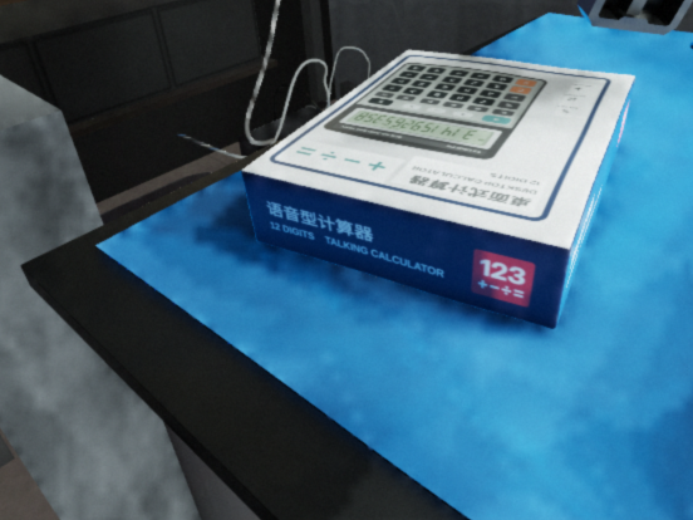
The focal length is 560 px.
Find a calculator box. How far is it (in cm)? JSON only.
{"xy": [417, 180], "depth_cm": 22.7}
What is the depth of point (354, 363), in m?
0.200
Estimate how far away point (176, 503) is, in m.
0.696
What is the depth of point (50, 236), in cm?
46.2
